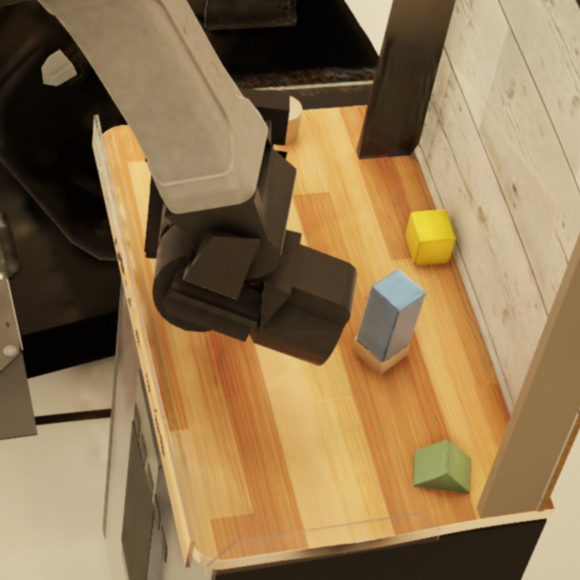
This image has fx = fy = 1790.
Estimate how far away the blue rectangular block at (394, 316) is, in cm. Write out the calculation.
Physical span ≈ 4.0 cm
Opposite edges: (365, 307), (416, 323)
Apparent span = √((416 - 365)² + (323 - 307)²) = 53 px
Depth = focal length · physical span / apparent span = 1790 · 4.0 / 53 = 135.1 cm
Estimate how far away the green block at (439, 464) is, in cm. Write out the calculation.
Physical span ≈ 4.0 cm
Opposite edges: (413, 463), (470, 467)
Apparent span = √((470 - 413)² + (467 - 463)²) = 57 px
Depth = focal length · physical span / apparent span = 1790 · 4.0 / 57 = 125.6 cm
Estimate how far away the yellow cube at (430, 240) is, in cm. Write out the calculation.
Physical span ≈ 4.1 cm
Opposite edges: (428, 210), (432, 264)
Apparent span = √((432 - 428)² + (264 - 210)²) = 54 px
Depth = focal length · physical span / apparent span = 1790 · 4.1 / 54 = 135.9 cm
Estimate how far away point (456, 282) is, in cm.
134.7
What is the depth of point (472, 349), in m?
1.31
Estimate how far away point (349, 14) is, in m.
1.65
